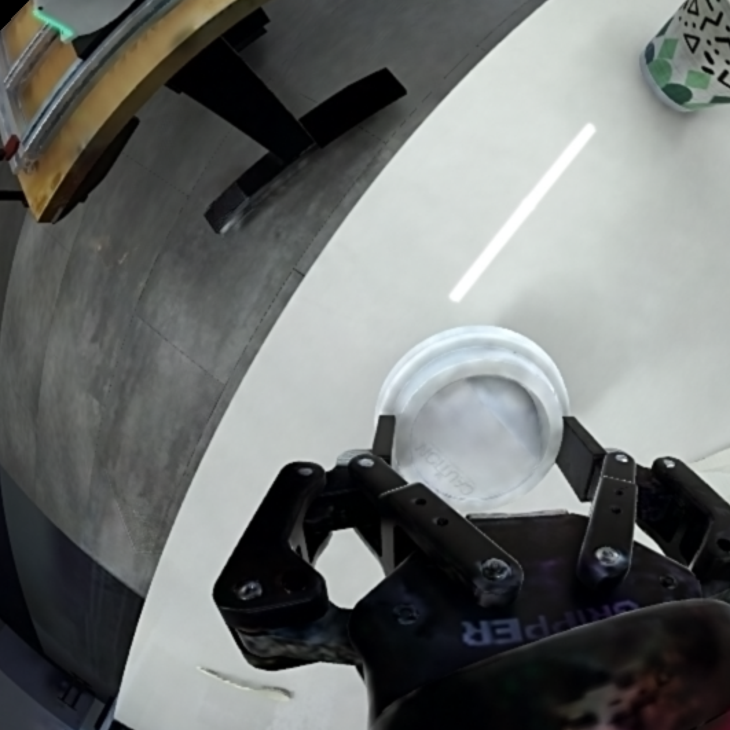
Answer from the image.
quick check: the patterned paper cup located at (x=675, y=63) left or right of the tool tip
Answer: right
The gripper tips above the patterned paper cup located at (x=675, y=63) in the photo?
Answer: no
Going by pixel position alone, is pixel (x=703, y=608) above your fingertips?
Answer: no
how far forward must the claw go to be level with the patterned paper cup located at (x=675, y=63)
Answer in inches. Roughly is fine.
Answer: 1
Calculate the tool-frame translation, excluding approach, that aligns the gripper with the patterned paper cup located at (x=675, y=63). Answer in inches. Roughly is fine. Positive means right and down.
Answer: (5, -8)
